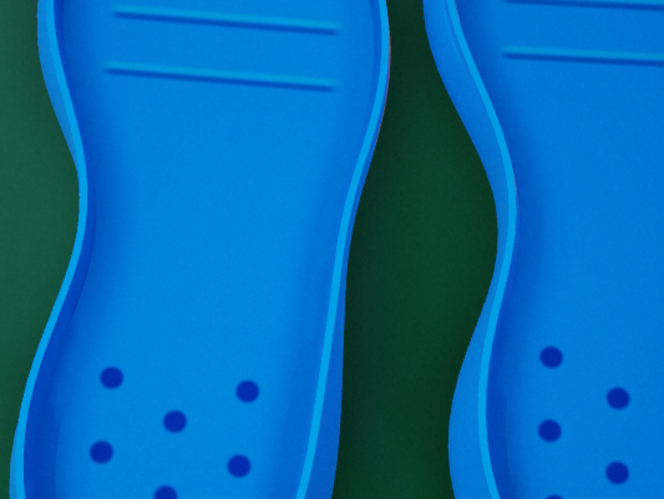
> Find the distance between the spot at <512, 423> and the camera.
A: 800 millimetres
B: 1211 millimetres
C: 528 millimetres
C
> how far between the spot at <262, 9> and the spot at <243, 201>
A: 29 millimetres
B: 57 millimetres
B
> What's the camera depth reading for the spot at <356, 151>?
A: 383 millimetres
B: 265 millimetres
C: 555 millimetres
C
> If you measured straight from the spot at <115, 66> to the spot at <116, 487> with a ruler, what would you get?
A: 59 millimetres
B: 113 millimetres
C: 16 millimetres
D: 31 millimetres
B
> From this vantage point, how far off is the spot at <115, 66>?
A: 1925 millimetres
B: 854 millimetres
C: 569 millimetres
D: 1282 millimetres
C
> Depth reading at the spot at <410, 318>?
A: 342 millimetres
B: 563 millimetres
B
